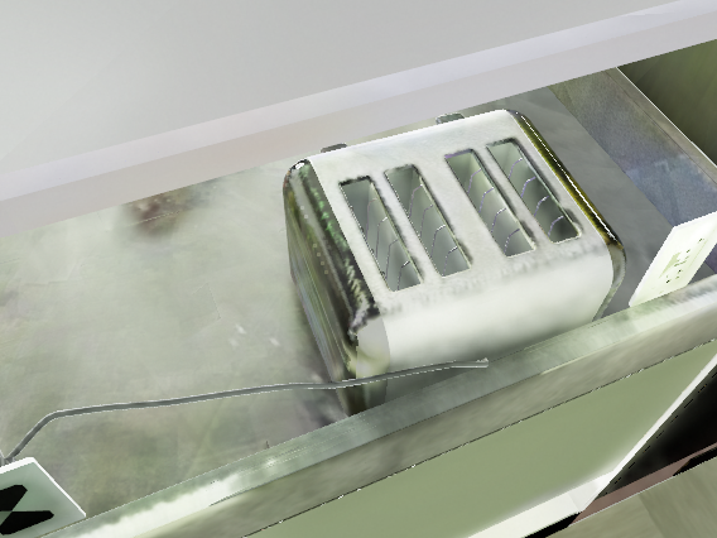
Prompt: Given the point at column 297, row 206 and the outlet at column 6, row 505, return the one closer to the camera.
Response: The outlet at column 6, row 505

Prompt: So how far is the point at column 495, row 96 from the outlet at column 6, row 505? (Unit: metres)
Response: 0.39 metres

Prompt: hey which is further back, the point at column 620, row 315 or the point at column 495, row 96
Response: The point at column 620, row 315

